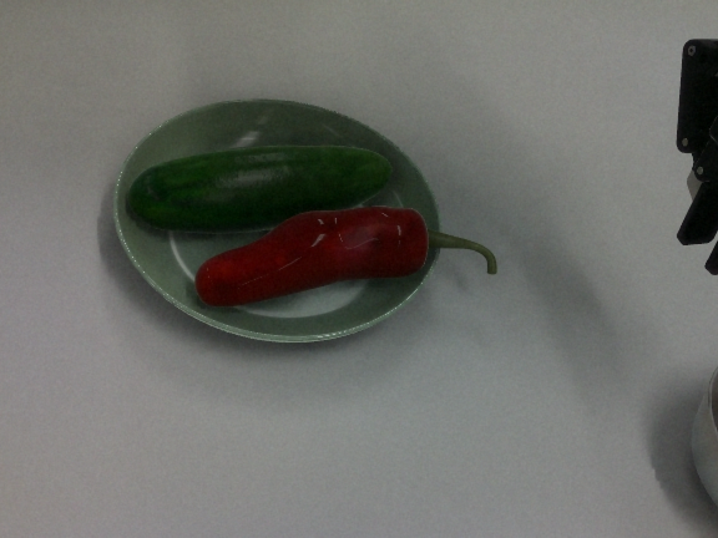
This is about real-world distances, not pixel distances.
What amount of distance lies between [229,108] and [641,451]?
0.336 metres

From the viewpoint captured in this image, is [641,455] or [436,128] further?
[436,128]

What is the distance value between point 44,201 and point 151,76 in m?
0.143

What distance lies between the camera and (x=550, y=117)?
26.25 inches

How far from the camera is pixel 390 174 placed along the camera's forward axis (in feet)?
1.796

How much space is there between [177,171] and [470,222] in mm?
202

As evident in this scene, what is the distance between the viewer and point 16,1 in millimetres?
632

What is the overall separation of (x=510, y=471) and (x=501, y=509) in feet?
0.078

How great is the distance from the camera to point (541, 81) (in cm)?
69.9

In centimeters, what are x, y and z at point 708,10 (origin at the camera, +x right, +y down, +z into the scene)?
(35.8, -26.4, 84.3)

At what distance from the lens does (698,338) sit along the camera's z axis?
538 millimetres

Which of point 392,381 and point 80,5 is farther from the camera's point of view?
point 80,5

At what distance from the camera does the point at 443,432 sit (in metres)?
0.454

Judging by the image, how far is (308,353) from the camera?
0.472 metres

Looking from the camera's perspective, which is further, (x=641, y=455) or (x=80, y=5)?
(x=80, y=5)

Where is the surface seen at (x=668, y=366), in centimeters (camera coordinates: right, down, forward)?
(19.4, 6.1, 51.6)

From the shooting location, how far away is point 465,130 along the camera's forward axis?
0.635 metres
